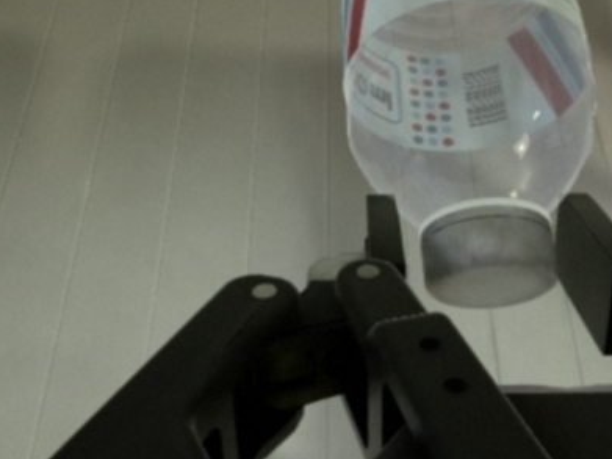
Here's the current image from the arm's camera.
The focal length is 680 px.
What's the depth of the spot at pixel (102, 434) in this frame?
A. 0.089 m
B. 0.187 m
A
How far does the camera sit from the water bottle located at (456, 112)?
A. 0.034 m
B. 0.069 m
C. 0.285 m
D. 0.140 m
D
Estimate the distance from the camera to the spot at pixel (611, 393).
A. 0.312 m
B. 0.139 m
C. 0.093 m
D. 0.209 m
C
